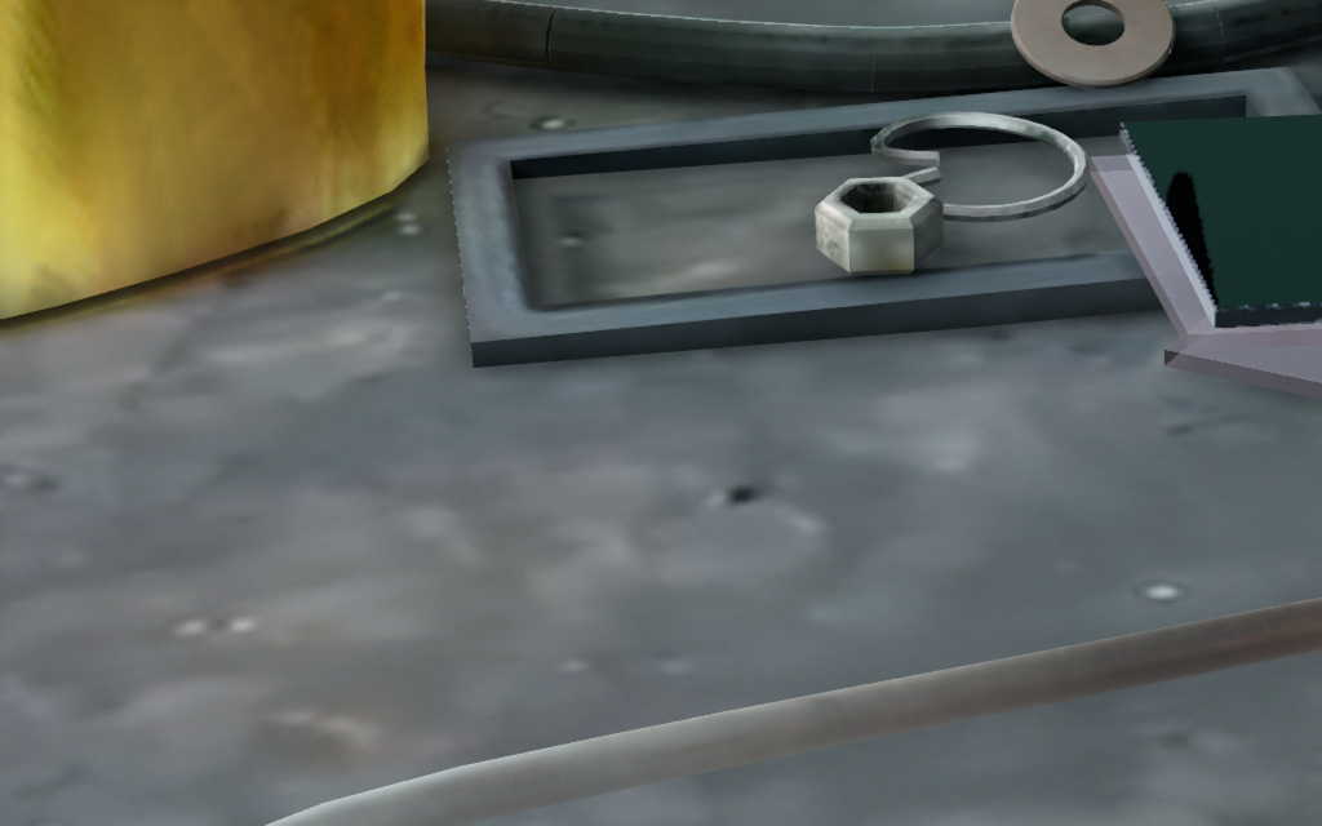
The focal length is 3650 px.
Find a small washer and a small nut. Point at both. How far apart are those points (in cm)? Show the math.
Small washer: at (1043, 41), depth ≈ 52.3 cm
Small nut: at (908, 223), depth ≈ 46.8 cm
Gap across the image ≈ 3.7 cm
Depth gap = 52.3 - 46.8 = 5.5 cm
Distance = √(gap across the image² + depth gap²) = √(3.7² + 5.5²) = 6.6 cm
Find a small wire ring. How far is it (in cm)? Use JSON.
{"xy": [897, 129], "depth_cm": 50.8}
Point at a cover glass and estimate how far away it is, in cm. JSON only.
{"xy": [1138, 216], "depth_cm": 47.2}
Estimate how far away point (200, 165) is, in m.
0.485
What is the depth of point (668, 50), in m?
0.529
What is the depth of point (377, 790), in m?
0.319
